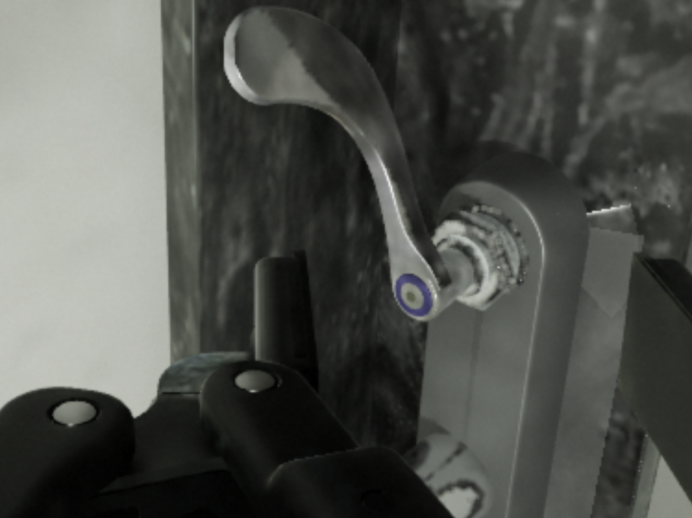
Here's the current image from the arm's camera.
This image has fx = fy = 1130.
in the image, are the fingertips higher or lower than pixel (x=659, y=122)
The fingertips are lower in the image.
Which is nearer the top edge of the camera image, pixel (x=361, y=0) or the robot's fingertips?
Pixel (x=361, y=0) is closer to the top edge than the robot's fingertips.
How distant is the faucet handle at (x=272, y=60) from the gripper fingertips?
About 16.2 cm.
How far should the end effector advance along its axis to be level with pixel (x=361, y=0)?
23.2 cm or so.
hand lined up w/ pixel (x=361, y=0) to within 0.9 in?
yes
